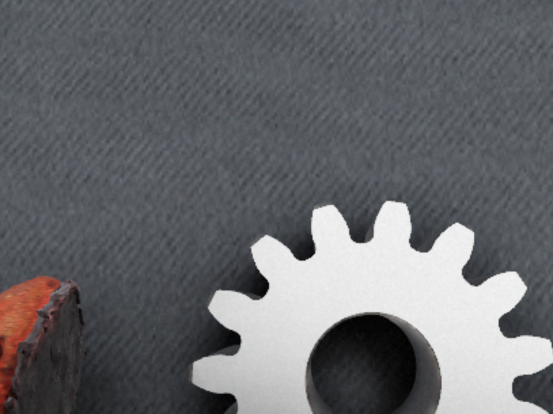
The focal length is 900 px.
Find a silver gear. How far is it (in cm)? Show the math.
Pixel: (472, 369)
Edges: (206, 306), (514, 306)
Size in pixels = 514 - 206 = 308 px
True size ≈ 3.6 cm
Distance = focal length · true size / size in pixels = 900 · 3.6 / 308 = 10.5 cm
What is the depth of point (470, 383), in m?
0.10
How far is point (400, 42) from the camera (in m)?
0.14
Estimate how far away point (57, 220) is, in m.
0.13
